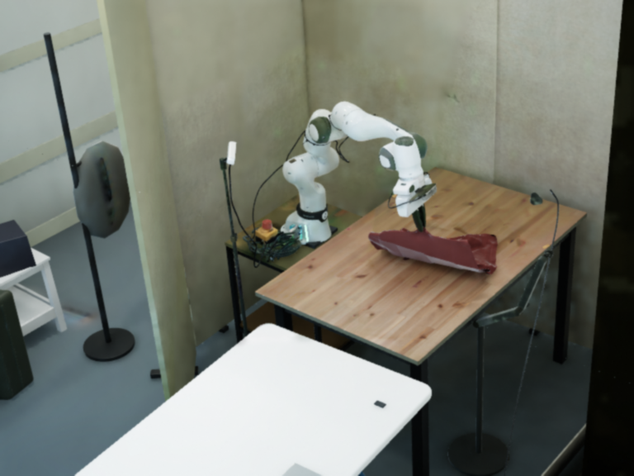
I'd like to know the distance between the wall panel at (176, 373) and the point at (353, 209). Report lengths in feet. Reply in plain English.
Answer: My estimate is 4.8 feet.
What distance separates the emergency stop button at (269, 232) from the dark red folded garment at (426, 244) in feet? Reply in plain English.
Answer: Looks like 2.9 feet.
distance camera the point at (534, 392)
Report lengths in feet. Reply in plain English.
Answer: Roughly 15.0 feet.
Which is nearer to the camera, would you say: the dark red folded garment at (426, 244) or the emergency stop button at (269, 232)? Reply in plain English.
Answer: The dark red folded garment is closer.
